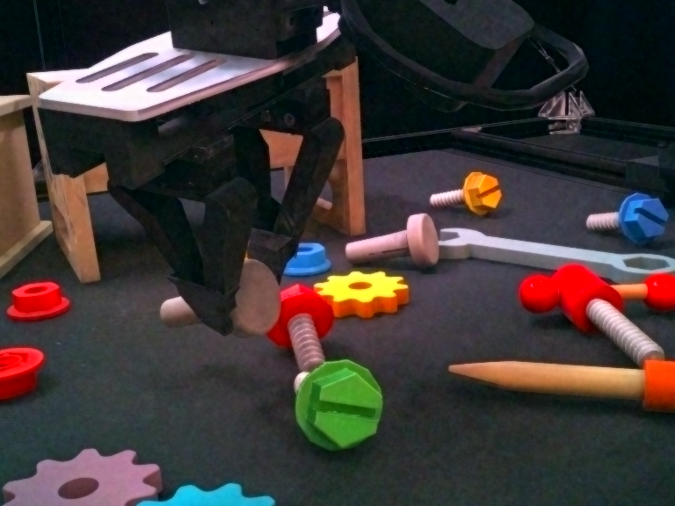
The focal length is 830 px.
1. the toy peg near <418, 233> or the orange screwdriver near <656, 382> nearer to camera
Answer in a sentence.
Looking at the toy peg near <418, 233> and the orange screwdriver near <656, 382>, the camera sits closer to the orange screwdriver.
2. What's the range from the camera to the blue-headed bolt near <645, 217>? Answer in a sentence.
From the look of it, the blue-headed bolt near <645, 217> is 53.3cm from the camera.
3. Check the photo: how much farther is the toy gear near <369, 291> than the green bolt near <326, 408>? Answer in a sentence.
Seen from the camera, the toy gear near <369, 291> lies further off than the green bolt near <326, 408> by about 15.5cm.
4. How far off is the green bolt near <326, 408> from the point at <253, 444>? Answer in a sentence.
A straight line from the point at <253, 444> to the green bolt near <326, 408> would be 3.8cm long.
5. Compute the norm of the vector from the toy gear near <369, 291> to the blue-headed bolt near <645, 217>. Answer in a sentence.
Taking depth into account, the toy gear near <369, 291> and the blue-headed bolt near <645, 217> are 20.0cm apart.
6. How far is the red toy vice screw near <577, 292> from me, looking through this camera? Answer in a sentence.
From the look of it, the red toy vice screw near <577, 292> is 40.2cm from the camera.
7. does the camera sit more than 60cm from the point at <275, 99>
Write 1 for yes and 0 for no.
0
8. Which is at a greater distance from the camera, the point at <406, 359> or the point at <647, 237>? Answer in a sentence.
Between the point at <406, 359> and the point at <647, 237>, the object deeper in the scene is the point at <647, 237>.
